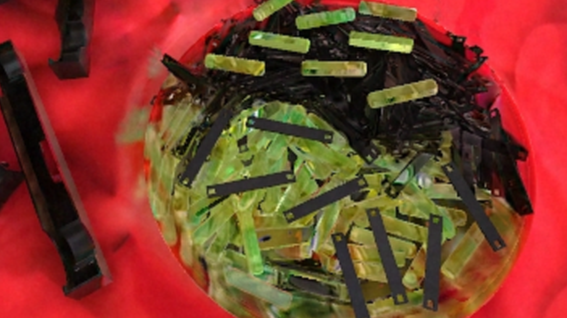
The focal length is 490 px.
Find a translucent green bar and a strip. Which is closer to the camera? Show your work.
Translucent green bar: pixel (294, 42), depth ≈ 31.0 cm
Strip: pixel (386, 260), depth ≈ 27.7 cm
Comparison: 27.7 < 31.0
Closer: strip
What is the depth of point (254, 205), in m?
0.306
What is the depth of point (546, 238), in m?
0.301
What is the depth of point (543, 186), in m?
0.317
